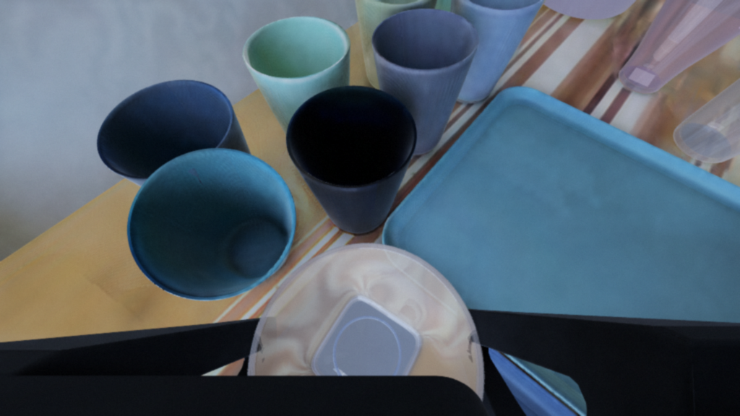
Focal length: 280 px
Depth of pixel (x=498, y=401) from the viewer? Report lengths in cm. Answer in a sentence.
I'd say 7.9 cm.
Compute the norm of the vector from the teal tumbler at (x=173, y=218) to the black tumbler at (x=338, y=132). Report lengths in cm. Answer in a sentence.
My estimate is 12.4 cm.
Please report the distance between the lens and pixel (x=656, y=166). Report lengths in cm. Tell me briefly.
27.8 cm, roughly.
How far back from the lens is the greyish blue tumbler at (x=418, y=75)? Report lengths in cm. Tell me briefly.
19.7 cm.
Need to know if the black tumbler at (x=338, y=132) is further from the camera than the teal tumbler at (x=173, y=218).
yep
Could you check which is nearer to the camera, pixel (x=463, y=231) or pixel (x=335, y=111)? Tell me briefly.
Pixel (x=335, y=111), by the look of it.
pixel (x=301, y=136) further than 47 cm from cam
nope
